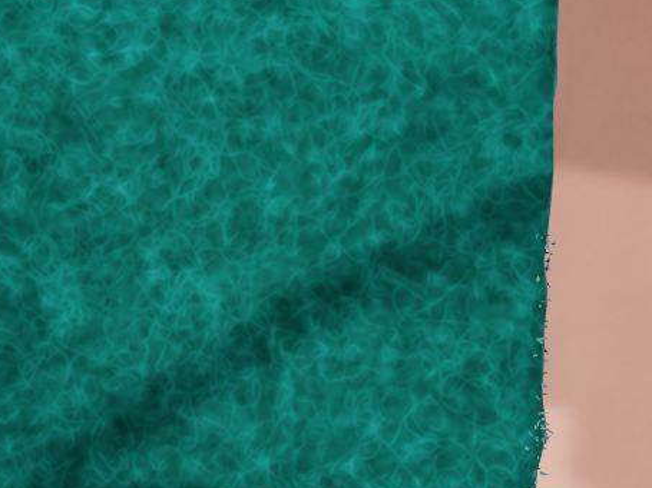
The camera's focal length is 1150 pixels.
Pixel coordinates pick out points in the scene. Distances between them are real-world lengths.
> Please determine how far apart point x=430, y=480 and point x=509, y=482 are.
0.6 cm
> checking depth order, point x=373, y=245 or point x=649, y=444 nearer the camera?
point x=373, y=245
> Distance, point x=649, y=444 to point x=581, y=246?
3.9 cm
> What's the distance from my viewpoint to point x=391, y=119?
8.9 cm
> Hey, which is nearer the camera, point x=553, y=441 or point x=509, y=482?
point x=509, y=482
